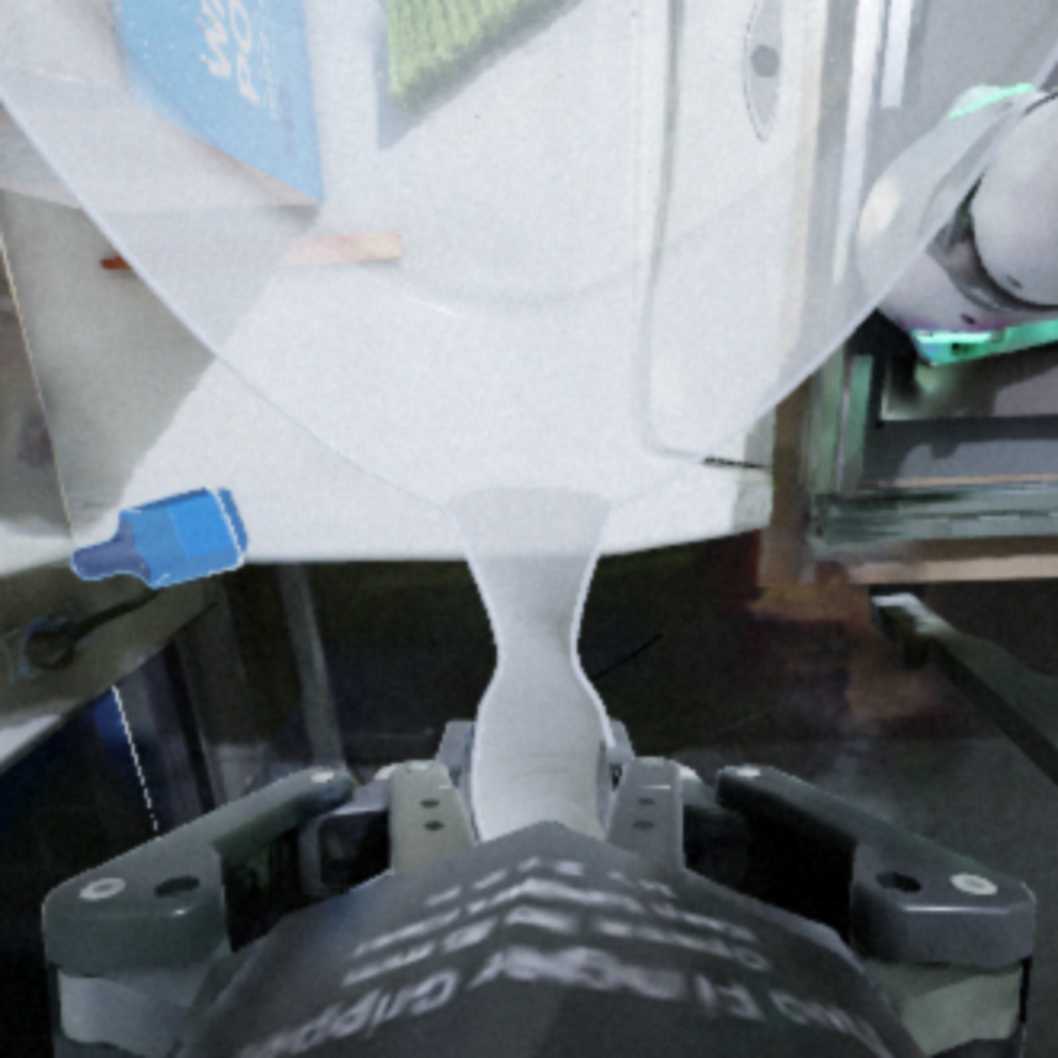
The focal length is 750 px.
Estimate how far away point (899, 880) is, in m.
0.107
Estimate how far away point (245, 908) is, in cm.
12.7
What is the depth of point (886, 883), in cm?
10.7
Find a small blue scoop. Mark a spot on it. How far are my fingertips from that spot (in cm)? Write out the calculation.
Where the fingertips would meet: pixel (536, 760), depth ≈ 19.9 cm
Small blue scoop: pixel (213, 517), depth ≈ 57.6 cm
Ahead = object depth - fingertip depth = 57.6 - 19.9 = 37.7 cm
Right of the fingertips ≈ -24.5 cm
Down from the fingertips ≈ -10.3 cm
Straight-line distance = √(ahead² + right² + down²) = √(37.7² + (-24.5)² + (-10.3)²) = 46.1 cm
